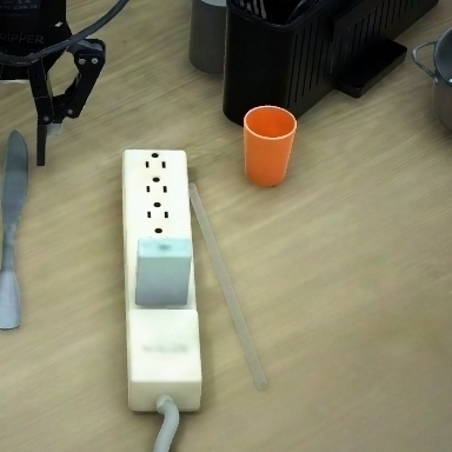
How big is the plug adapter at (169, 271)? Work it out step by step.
Physical size ≈ 3.9 cm
Endpoints: (135, 270), (190, 272)
Size in pixels = √((190 - 135)² + (272 - 270)²) = 55 px
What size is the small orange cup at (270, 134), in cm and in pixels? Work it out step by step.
Physical size ≈ 6.2 cm
Endpoints: (270, 105), (270, 185)
Size in pixels = 185 - 105 = 80 px
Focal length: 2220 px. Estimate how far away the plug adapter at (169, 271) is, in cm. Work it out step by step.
Depth = focal length · physical size / size in pixels = 2220 · 3.9 / 55 = 157.4 cm
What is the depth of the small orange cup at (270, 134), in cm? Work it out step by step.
Depth = focal length · physical size / size in pixels = 2220 · 6.2 / 80 = 172.1 cm
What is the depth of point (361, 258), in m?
1.66
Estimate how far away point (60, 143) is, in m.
1.75
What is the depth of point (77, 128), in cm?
176.3
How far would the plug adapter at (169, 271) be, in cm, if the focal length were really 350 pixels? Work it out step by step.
Depth = focal length · physical size / size in pixels = 350 · 3.9 / 55 = 24.8 cm
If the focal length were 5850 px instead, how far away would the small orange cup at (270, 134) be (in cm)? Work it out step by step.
Depth = focal length · physical size / size in pixels = 5850 · 6.2 / 80 = 453.4 cm
